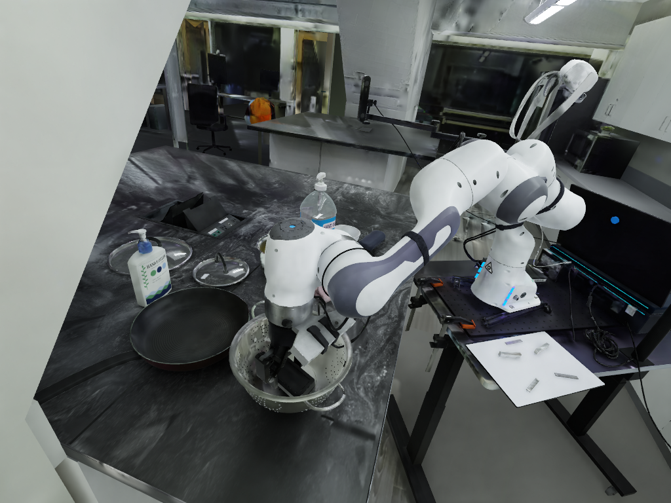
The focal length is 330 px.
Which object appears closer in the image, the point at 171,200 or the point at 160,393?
the point at 160,393

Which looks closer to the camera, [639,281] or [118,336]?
[118,336]

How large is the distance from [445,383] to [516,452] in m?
0.914

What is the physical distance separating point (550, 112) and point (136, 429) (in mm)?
1438

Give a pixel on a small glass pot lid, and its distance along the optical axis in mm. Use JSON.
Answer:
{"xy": [234, 273], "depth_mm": 1013}

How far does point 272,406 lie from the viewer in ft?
1.944

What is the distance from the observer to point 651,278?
995 millimetres

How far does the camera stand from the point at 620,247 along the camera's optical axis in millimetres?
1065

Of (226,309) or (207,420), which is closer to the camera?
(207,420)

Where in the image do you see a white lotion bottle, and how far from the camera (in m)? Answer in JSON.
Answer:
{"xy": [146, 289], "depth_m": 0.853}

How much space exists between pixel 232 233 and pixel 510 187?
0.985m

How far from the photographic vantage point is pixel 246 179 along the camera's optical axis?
1832 millimetres

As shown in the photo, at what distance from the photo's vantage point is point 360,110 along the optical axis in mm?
1351

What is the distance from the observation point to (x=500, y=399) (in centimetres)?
201.1

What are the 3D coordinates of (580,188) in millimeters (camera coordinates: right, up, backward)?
(869, 224, -1159)

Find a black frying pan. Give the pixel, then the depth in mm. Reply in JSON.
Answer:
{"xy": [200, 329], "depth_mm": 823}

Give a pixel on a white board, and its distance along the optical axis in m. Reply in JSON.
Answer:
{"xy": [536, 365], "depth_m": 0.904}

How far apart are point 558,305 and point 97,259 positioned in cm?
156.0

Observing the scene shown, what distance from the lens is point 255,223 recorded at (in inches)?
54.30

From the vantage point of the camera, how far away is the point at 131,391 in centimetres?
66.5

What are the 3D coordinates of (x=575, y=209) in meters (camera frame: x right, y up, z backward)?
(0.617, 0.109, -0.842)
